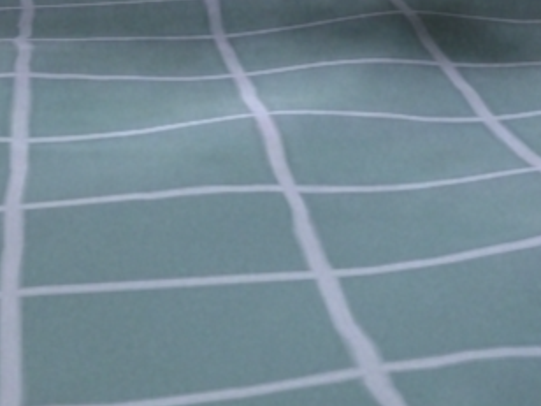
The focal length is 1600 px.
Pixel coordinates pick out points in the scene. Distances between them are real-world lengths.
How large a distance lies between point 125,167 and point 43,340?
0.07 meters

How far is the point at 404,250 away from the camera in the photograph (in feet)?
0.86

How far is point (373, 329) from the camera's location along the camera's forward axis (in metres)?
0.23

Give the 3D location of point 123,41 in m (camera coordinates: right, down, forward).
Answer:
(-0.036, -0.040, 0.394)

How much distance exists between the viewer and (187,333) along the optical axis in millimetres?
234

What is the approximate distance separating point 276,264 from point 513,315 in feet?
0.14

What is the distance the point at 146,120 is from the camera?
1.085 ft

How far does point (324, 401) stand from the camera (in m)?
0.21

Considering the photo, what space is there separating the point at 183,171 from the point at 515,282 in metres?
0.08

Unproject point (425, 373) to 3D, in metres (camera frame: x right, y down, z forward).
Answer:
(0.021, 0.023, 0.213)

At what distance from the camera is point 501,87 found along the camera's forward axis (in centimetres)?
35.4

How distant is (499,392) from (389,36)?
0.623 ft

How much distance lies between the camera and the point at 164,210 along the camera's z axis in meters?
0.28

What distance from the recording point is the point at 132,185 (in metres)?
0.29

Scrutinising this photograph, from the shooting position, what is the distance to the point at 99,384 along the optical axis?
0.22 meters

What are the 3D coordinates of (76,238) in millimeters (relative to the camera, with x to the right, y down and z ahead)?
(-32, 6, 269)
